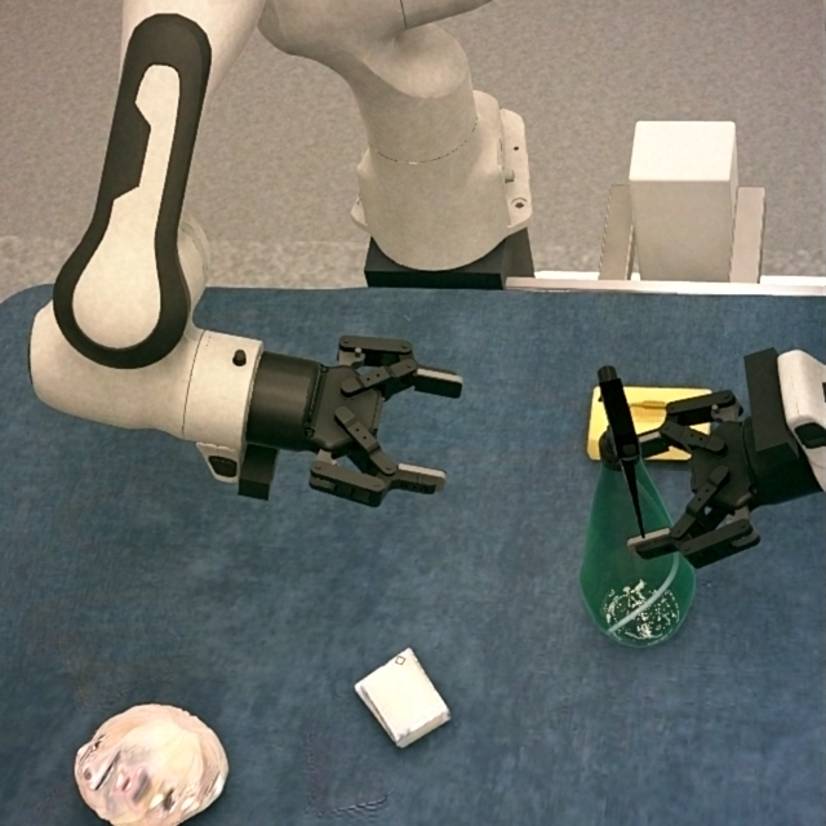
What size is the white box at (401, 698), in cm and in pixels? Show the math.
Real size ≈ 7.2 cm
Opposite edges: (381, 667), (425, 734)
Apparent size = √((425 - 381)² + (734 - 667)²) = 80 px
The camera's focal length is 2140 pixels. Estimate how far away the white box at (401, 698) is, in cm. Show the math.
Distance from the camera = focal length × real size / apparent size = 2140 × 7.2 / 80 = 192.6 cm
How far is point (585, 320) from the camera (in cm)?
207.8
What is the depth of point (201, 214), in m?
3.271
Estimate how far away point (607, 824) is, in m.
1.760
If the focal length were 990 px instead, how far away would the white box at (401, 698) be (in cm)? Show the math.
Distance from the camera = focal length × real size / apparent size = 990 × 7.2 / 80 = 89.1 cm
